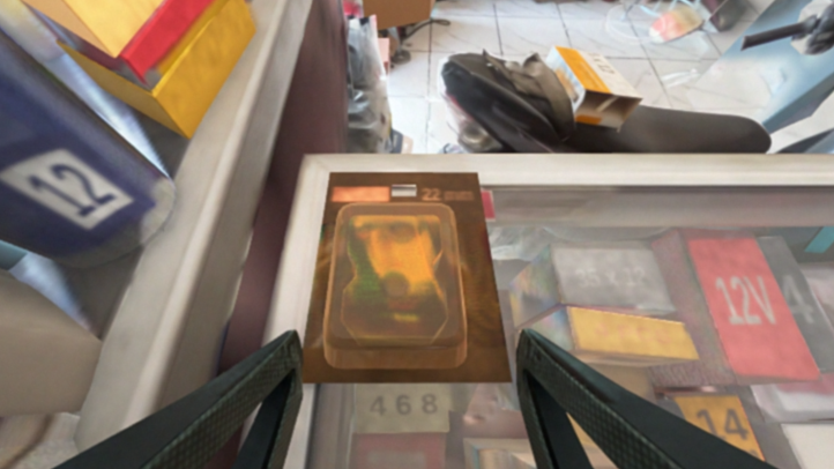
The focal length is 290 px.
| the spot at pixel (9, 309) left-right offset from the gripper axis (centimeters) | left 14.0 |
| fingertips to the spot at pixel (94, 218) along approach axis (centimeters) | 3.8 |
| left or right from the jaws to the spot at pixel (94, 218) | left |
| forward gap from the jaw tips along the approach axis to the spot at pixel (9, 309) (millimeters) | 9 |
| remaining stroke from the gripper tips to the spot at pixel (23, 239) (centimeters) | 2.9 |
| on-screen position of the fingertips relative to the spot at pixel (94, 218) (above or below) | below |
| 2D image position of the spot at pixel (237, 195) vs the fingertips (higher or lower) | higher |
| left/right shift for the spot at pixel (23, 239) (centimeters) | left 14.7 |
